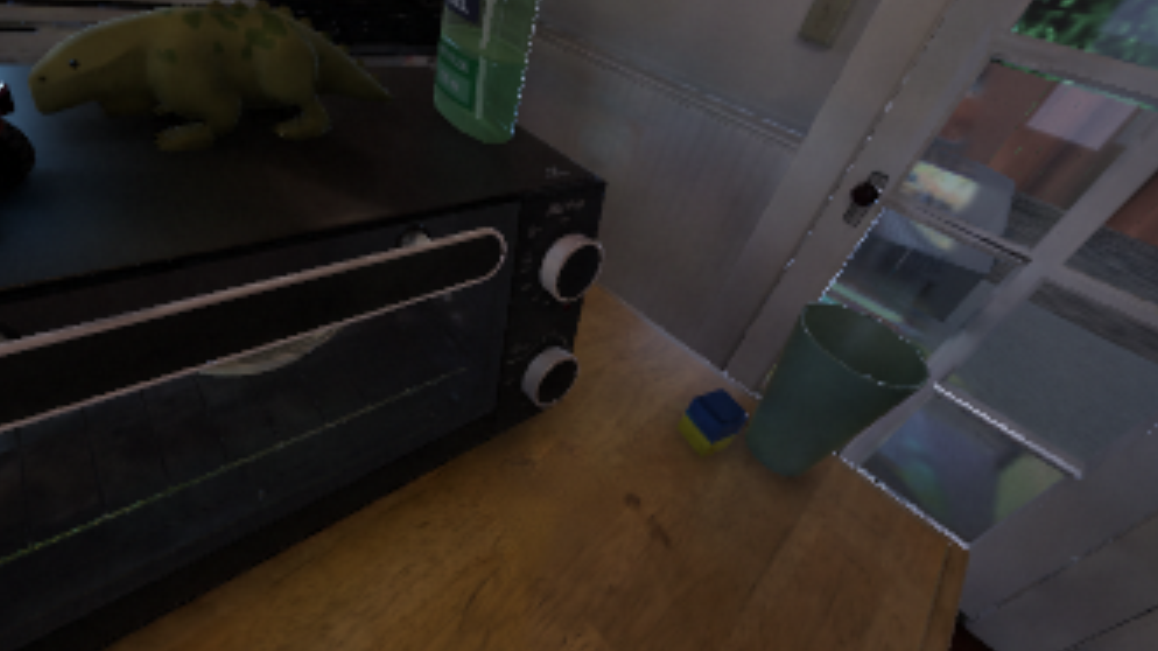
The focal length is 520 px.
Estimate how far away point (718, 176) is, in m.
1.466
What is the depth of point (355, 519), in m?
0.329
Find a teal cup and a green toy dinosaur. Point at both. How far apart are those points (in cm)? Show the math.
Teal cup: at (830, 348), depth ≈ 42.9 cm
Green toy dinosaur: at (208, 85), depth ≈ 23.8 cm
Gap in the image plane ≈ 42.3 cm
Depth gap = 42.9 - 23.8 = 19.1 cm
Total distance = sqrt(gap in the image plane^2 + depth gap^2) = sqrt(42.3^2 + 19.1^2) = 46.4 cm
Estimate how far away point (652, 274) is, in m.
1.718
